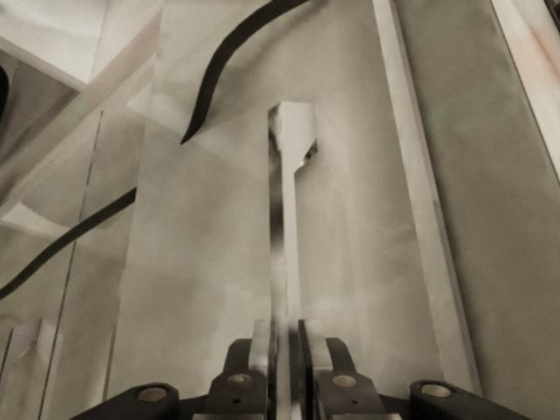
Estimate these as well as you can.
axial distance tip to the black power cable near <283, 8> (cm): 10
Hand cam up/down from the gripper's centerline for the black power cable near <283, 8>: up
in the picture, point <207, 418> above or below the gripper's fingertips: below
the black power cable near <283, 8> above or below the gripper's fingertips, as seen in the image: above
